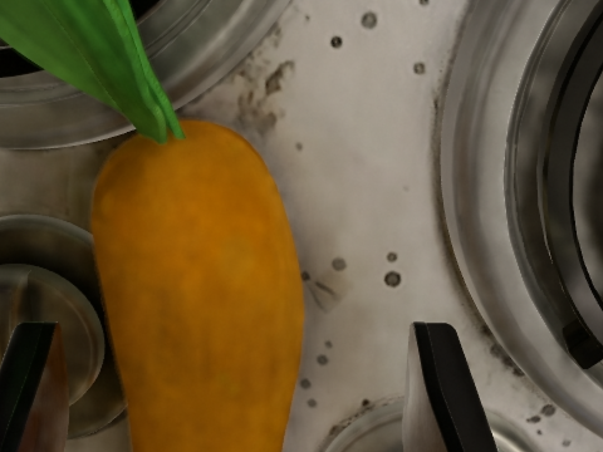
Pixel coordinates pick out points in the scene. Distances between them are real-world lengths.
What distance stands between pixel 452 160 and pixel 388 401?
0.057 meters

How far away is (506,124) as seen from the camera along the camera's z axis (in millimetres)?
172

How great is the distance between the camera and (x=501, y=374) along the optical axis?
200 millimetres

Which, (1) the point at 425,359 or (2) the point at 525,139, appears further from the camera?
(2) the point at 525,139

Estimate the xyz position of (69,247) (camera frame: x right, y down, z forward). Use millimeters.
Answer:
(-49, 5, 197)

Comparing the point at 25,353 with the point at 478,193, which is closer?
the point at 25,353

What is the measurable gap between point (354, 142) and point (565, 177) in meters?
0.042

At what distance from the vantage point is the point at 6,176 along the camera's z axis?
19.8cm

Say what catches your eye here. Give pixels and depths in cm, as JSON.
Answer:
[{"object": "toy carrot", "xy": [209, 211], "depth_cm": 15.7}]

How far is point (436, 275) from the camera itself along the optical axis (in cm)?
19.5

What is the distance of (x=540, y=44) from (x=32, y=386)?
4.13 inches

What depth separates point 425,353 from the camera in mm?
136

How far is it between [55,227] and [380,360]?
74mm

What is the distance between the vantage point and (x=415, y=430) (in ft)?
0.457

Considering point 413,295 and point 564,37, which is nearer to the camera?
point 564,37

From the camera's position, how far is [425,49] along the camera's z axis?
18.1 cm

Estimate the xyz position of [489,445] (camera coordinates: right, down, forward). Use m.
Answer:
(0.023, 0.027, 0.120)

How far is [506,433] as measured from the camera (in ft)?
0.653
